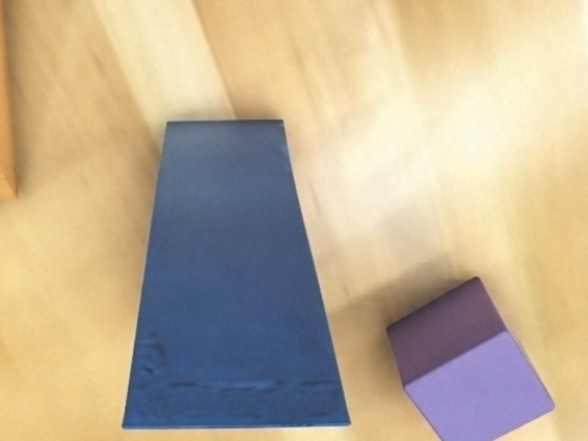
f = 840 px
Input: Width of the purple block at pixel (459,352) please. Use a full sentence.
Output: Side to side, the width of the purple block at pixel (459,352) is about 38 mm.
